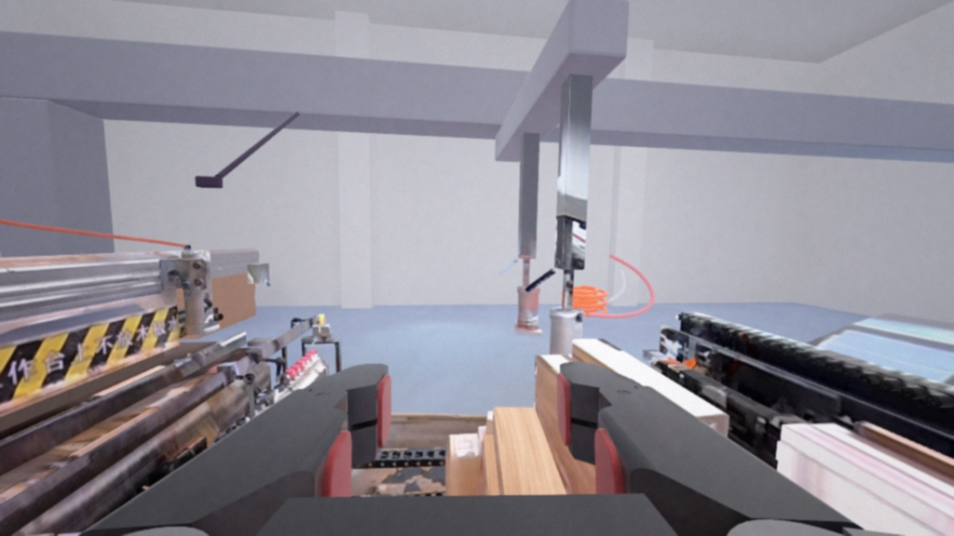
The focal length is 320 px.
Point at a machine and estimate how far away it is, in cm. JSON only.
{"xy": [154, 379], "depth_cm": 64.8}
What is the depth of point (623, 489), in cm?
9.4
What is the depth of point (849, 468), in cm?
39.8
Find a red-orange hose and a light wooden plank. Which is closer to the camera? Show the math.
Red-orange hose: at (83, 233), depth ≈ 56.7 cm
Light wooden plank: at (520, 438), depth ≈ 27.5 cm
Comparison: 27.5 < 56.7
Closer to the camera: light wooden plank
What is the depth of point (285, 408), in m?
0.13
